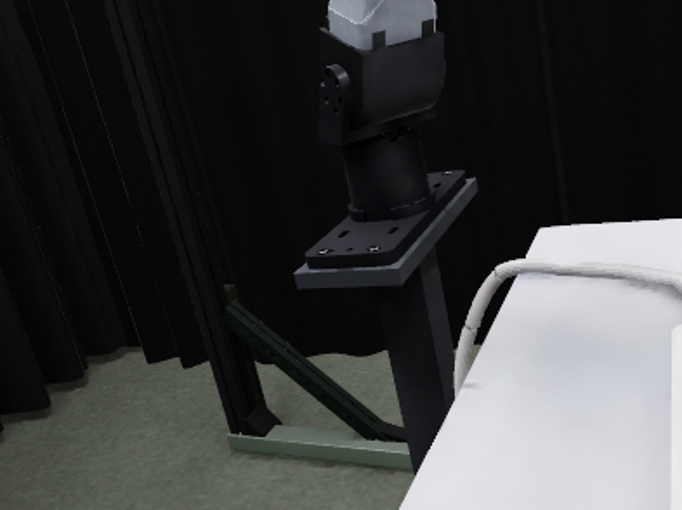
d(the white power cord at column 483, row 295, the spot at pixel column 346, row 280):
105mm.
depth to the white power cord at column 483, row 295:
444mm.
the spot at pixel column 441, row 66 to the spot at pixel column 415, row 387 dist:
263mm.
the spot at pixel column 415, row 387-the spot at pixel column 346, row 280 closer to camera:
The spot at pixel column 346, row 280.
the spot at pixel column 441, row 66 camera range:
527mm.
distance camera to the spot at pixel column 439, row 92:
540mm.
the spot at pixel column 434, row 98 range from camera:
542mm.
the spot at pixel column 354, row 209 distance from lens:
583mm.
